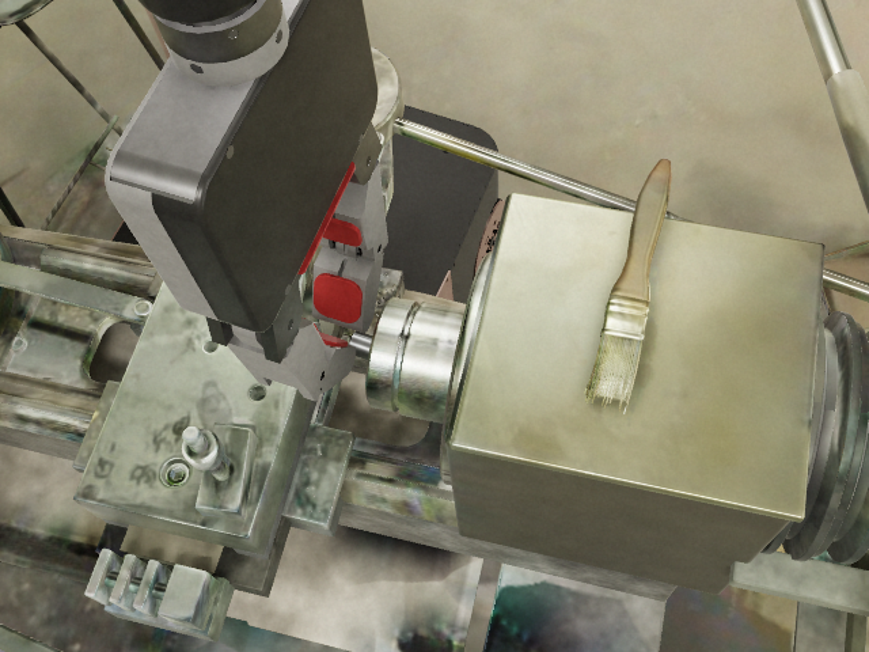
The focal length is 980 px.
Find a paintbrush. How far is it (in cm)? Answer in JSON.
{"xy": [632, 318], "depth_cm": 50.2}
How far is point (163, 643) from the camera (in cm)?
74.8
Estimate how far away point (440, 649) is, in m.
0.732
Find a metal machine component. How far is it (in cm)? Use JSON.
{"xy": [179, 463], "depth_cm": 59.9}
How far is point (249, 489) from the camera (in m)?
0.585
